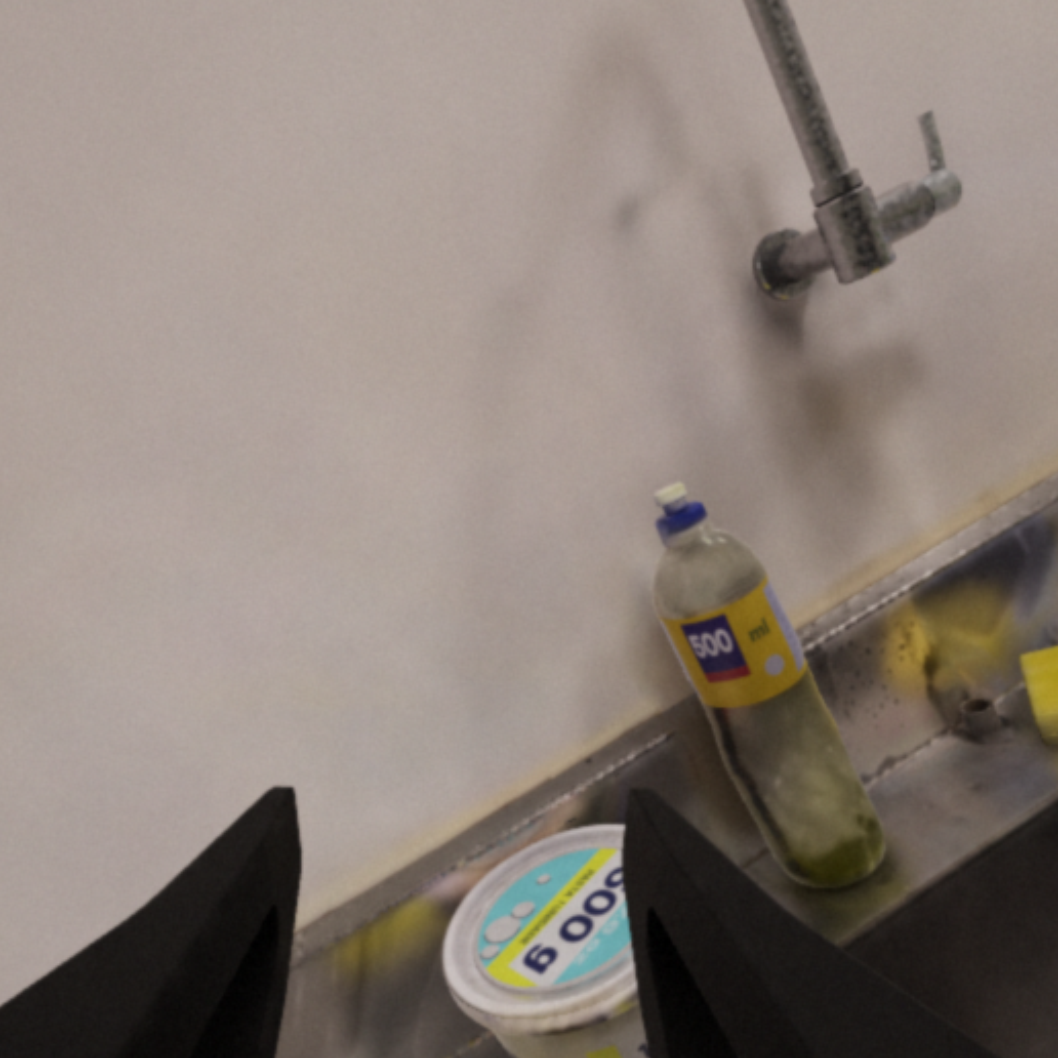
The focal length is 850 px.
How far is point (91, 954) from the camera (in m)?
0.07
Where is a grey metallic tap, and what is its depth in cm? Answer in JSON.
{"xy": [841, 240], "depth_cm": 41.1}
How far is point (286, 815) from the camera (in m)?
0.11
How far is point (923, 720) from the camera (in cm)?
50.4
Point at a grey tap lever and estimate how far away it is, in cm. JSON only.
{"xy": [940, 193], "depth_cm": 41.7}
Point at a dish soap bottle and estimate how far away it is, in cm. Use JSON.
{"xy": [759, 696], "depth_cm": 40.9}
